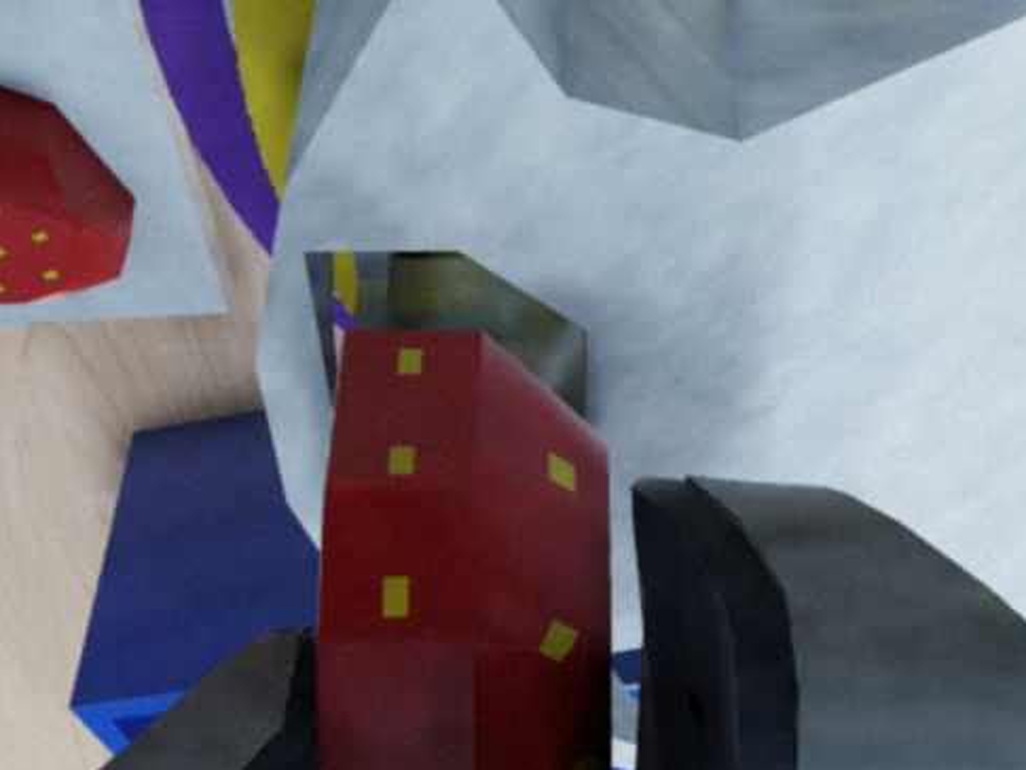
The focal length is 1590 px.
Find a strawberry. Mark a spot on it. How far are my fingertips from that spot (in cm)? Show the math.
Where the fingertips would meet: at (480, 687), depth: about 12.1 cm
Strawberry: at (483, 639), depth: about 10.1 cm
Forward = object depth - fingertip depth = 10.1 - 12.1 = -2.0 cm
Right of the fingertips: about 0.1 cm
Down from the fingertips: about -0.6 cm
Total distance = sqrt(forward^2 + right^2 + down^2) = sqrt((-2.0)^2 + 0.1^2 + (-0.6)^2) = 2.1 cm
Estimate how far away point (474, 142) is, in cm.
11.0
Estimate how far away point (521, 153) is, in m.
0.111
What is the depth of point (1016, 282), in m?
0.121
